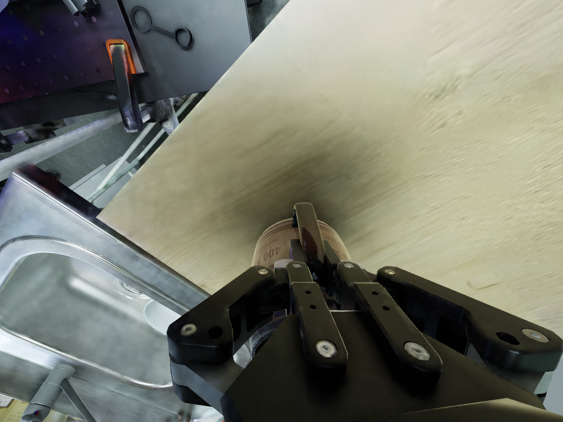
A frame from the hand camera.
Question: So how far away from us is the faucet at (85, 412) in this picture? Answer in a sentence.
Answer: The faucet at (85, 412) sits about 43.6 cm away.

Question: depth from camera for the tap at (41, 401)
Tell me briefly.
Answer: Around 43.3 cm.

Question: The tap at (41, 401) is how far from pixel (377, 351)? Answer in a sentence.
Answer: The distance is about 73.2 cm.

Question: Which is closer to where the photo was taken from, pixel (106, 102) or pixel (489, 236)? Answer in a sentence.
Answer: Pixel (489, 236) is closest.

